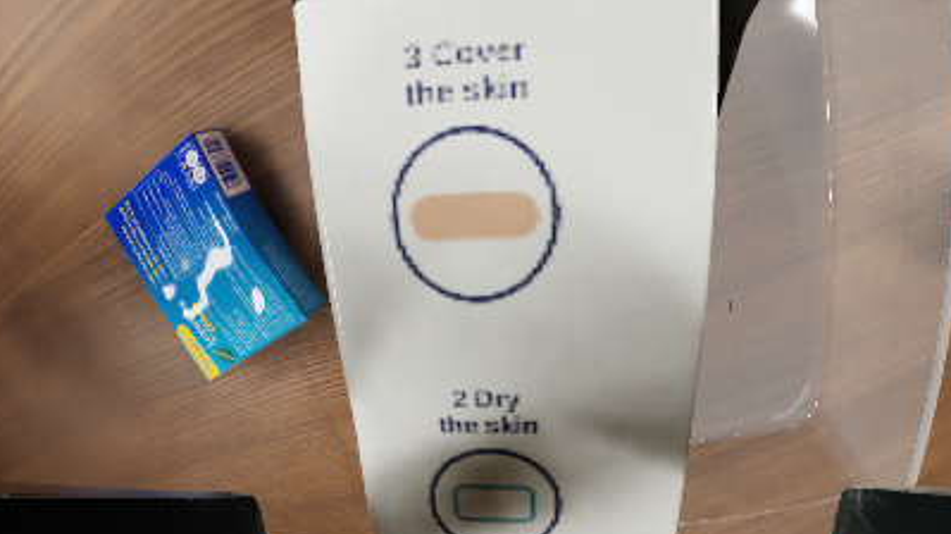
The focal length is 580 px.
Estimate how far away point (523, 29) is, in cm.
4.6
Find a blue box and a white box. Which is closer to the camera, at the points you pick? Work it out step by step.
Blue box: at (230, 303), depth ≈ 26.2 cm
White box: at (537, 482), depth ≈ 6.0 cm
Comparison: 6.0 < 26.2
Closer: white box
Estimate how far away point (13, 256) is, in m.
0.29
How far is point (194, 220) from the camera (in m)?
0.25
